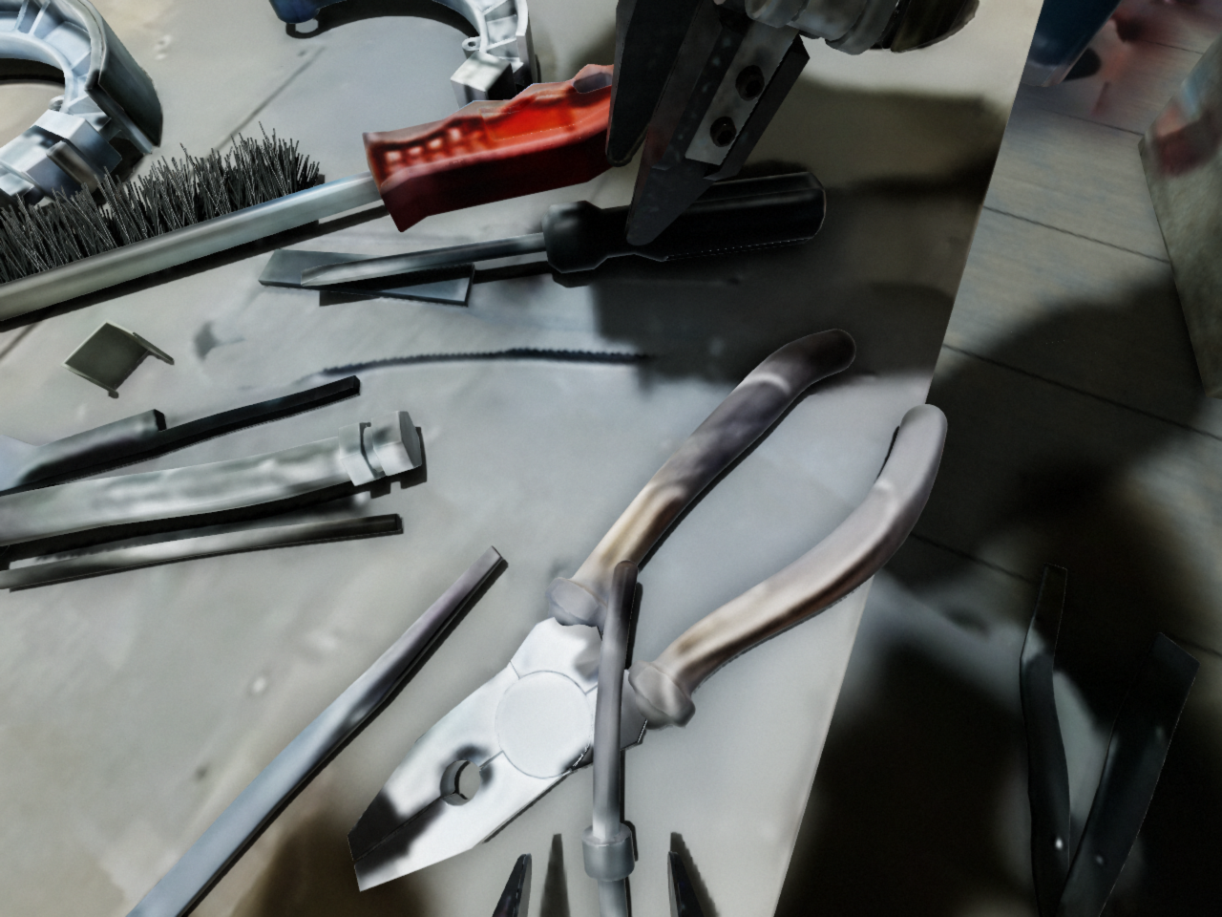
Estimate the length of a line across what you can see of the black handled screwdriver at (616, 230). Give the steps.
Real size ≈ 16.9 cm
Opposite edges: (301, 270), (825, 204)
Size in the image = √((825 − 301)² + (270 − 204)²) = 528 px
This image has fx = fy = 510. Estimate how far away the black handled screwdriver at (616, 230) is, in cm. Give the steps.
Depth = focal length × real size ÷ size in the image = 510 × 16.9 ÷ 528 = 16.3 cm
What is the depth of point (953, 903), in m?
0.303
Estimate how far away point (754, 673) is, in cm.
12.9
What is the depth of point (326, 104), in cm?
20.7
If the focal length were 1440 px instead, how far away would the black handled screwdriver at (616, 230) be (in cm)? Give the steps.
Depth = focal length × real size ÷ size in the image = 1440 × 16.9 ÷ 528 = 46.1 cm
